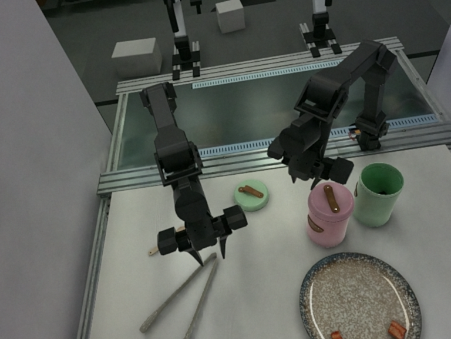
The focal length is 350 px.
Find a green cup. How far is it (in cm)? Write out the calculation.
Position in the image: (377, 179)
Opposite edges: (362, 223), (389, 164)
Size in pixels = sqrt((389 - 362)**2 + (223 - 164)**2) = 65 px
Real size ~ 18.2 cm
Distance = focal length * real size / size in pixels = 350 * 18.2 / 65 = 98.0 cm
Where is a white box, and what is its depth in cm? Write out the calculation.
Position in the image: (230, 23)
Opposite edges: (217, 19), (243, 13)
Size in pixels = sqrt((243 - 217)**2 + (19 - 13)**2) = 27 px
Real size ~ 12.9 cm
Distance = focal length * real size / size in pixels = 350 * 12.9 / 27 = 167.2 cm
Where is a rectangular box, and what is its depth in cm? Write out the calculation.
Position in the image: (135, 63)
Opposite edges: (113, 61), (161, 55)
Size in pixels = sqrt((161 - 113)**2 + (61 - 55)**2) = 48 px
Real size ~ 22.2 cm
Distance = focal length * real size / size in pixels = 350 * 22.2 / 48 = 161.9 cm
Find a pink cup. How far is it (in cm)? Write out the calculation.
Position in the image: (325, 234)
Opposite edges: (306, 225), (345, 233)
Size in pixels = sqrt((345 - 306)**2 + (233 - 225)**2) = 40 px
Real size ~ 10.2 cm
Distance = focal length * real size / size in pixels = 350 * 10.2 / 40 = 89.2 cm
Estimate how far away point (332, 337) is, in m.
0.787
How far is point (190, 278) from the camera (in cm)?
93.7
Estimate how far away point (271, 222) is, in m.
1.018
